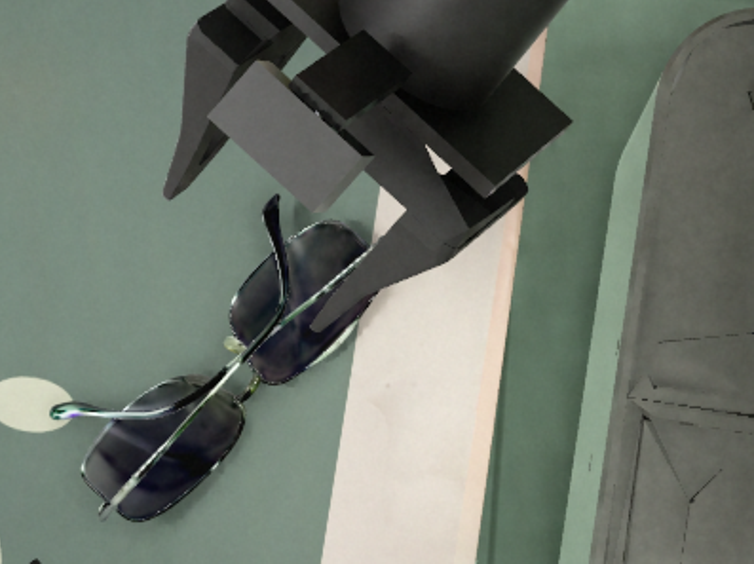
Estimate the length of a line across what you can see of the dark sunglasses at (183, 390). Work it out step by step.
Real size ≈ 13.3 cm
Endpoints: (85, 483), (353, 230)
Size in pixels = √((353 − 85)² + (483 − 230)²) = 369 px
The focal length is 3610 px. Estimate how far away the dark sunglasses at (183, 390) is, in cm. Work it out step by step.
Depth = focal length × real size / size in pixels = 3610 × 13.3 / 369 = 130.1 cm
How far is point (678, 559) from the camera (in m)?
1.600
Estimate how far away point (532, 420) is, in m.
1.856
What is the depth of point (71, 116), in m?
1.318
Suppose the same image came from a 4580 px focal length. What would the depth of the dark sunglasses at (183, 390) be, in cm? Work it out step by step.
Depth = focal length × real size / size in pixels = 4580 × 13.3 / 369 = 165.1 cm
